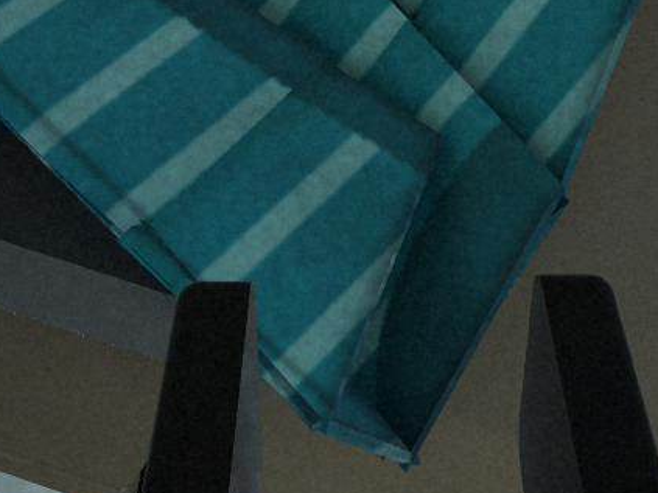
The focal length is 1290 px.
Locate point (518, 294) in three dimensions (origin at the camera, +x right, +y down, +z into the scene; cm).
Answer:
(6.2, 1.6, 42.4)

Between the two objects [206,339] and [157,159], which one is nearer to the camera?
[206,339]

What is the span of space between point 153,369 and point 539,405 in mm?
351

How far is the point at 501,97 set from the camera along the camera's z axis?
319 mm

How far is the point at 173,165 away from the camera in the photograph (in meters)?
0.29

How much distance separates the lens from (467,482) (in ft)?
1.51

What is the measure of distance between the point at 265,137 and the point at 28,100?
0.05 meters

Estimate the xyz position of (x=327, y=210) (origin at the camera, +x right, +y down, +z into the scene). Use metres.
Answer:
(0.000, -0.008, 0.298)

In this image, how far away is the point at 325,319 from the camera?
28.6 cm

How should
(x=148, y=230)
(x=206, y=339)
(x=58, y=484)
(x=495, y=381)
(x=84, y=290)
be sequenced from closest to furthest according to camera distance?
(x=206, y=339) → (x=148, y=230) → (x=84, y=290) → (x=495, y=381) → (x=58, y=484)

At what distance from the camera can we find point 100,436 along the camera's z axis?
0.46 metres

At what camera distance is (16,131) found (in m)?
0.29

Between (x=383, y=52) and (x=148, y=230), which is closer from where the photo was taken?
(x=148, y=230)

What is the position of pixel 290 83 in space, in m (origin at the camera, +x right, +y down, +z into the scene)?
(-0.009, -0.039, 0.313)

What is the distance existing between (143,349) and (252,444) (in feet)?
0.88

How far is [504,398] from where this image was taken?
443mm

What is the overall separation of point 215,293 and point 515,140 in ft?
0.70

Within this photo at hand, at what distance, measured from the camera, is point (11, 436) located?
46.6cm

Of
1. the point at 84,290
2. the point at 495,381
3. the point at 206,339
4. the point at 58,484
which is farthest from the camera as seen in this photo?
the point at 58,484

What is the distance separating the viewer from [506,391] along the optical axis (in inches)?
17.39

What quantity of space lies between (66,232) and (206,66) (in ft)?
0.29

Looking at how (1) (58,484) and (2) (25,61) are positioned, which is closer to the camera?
(2) (25,61)

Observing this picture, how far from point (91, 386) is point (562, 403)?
37.4 cm
